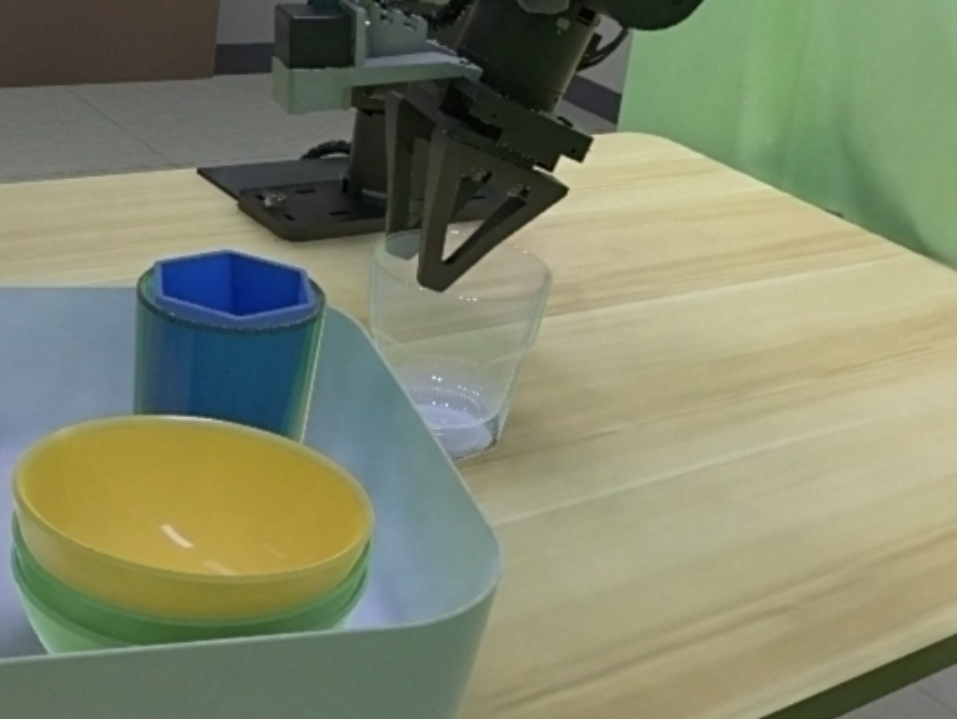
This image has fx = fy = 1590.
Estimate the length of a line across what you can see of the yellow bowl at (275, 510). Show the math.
Real span ≈ 11.6 cm
Edge pixels: (14, 501), (370, 533)
Apparent span = sqrt((370 - 14)^2 + (533 - 501)^2) = 357 px
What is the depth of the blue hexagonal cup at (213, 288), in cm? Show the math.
Real span ≈ 6.1 cm
Edge pixels: (154, 288), (310, 288)
Apparent span = 310 - 154 = 156 px
Distance from the camera = focal length * real span / apparent span = 1590 * 6.1 / 156 = 62.2 cm
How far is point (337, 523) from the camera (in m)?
0.557
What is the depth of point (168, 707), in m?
0.462
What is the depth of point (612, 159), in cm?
124.7
